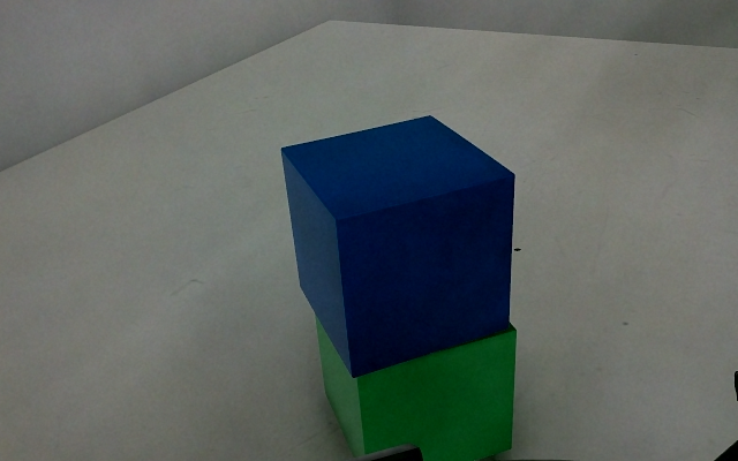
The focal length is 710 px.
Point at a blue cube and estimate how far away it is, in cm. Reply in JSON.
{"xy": [412, 188], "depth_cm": 18.2}
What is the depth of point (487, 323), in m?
0.206
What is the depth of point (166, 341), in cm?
29.8
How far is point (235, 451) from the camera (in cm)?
24.3
